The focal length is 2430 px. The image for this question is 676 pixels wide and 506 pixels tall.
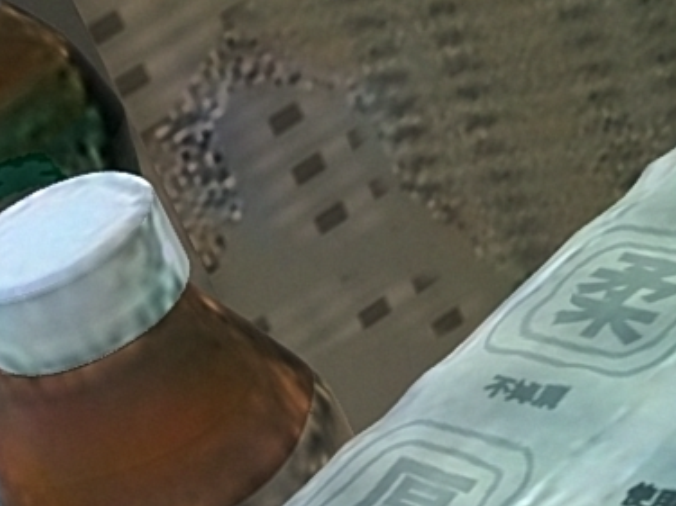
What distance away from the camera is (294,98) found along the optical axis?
2.509 feet

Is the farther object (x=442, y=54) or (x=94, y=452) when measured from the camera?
(x=442, y=54)

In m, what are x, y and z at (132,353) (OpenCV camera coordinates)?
(-0.035, 0.017, 0.416)

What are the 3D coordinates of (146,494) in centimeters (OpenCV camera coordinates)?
(-3.3, 4.2, 41.7)

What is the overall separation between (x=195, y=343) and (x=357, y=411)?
388 millimetres

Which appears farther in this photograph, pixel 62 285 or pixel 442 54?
pixel 442 54

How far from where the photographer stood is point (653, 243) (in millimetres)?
425

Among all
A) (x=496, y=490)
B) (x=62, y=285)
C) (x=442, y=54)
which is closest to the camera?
(x=496, y=490)

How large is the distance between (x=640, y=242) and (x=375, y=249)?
368 mm

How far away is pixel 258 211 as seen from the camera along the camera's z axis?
2.522ft

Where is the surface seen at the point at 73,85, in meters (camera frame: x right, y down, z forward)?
(-0.056, -0.035, 0.514)

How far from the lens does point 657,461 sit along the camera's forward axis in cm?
37.3

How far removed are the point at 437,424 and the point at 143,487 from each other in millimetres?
53

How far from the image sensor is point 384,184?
31.05 inches

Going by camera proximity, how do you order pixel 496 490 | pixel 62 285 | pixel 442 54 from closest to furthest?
pixel 496 490 < pixel 62 285 < pixel 442 54

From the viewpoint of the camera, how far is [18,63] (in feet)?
1.664

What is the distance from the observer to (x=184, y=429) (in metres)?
0.416

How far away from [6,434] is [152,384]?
0.030 m

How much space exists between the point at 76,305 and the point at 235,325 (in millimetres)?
36

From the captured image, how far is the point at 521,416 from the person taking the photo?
39.5cm

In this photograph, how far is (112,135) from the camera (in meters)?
0.519

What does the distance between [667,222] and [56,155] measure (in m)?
0.143
